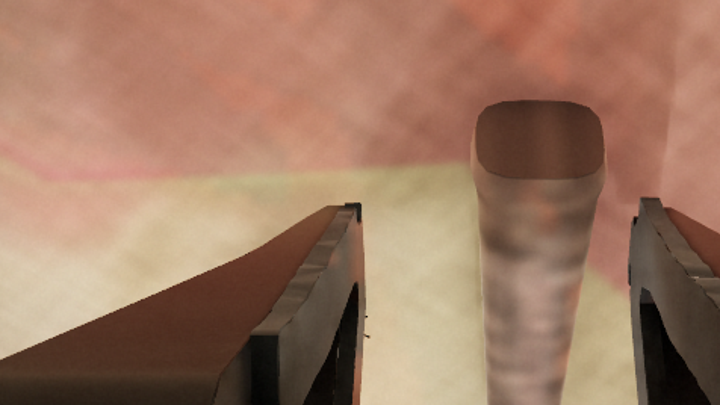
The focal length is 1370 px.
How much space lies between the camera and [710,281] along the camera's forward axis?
0.433 feet

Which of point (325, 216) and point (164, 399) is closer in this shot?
point (164, 399)

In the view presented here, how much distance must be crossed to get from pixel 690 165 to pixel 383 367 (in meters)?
0.060

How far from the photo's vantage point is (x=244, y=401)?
4.62 inches

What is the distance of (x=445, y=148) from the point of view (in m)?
0.182

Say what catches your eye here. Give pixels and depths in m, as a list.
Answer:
- brown tapered stick [525,268]: 0.177 m

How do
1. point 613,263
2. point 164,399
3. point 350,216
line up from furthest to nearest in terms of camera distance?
point 613,263
point 350,216
point 164,399

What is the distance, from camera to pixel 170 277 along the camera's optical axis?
20.1 cm

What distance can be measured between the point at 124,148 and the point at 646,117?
0.227 feet

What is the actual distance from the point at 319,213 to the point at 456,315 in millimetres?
38

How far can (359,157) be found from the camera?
184 millimetres

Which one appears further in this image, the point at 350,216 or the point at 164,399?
the point at 350,216

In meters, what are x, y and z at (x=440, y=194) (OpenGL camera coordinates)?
(0.011, 0.001, -0.188)

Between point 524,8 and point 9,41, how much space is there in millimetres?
64

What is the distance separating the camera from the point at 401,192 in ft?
0.616

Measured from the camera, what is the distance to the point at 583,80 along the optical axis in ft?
0.568

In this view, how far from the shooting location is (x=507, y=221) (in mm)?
171

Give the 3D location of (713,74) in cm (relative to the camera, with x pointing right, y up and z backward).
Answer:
(4.5, 1.6, -17.1)
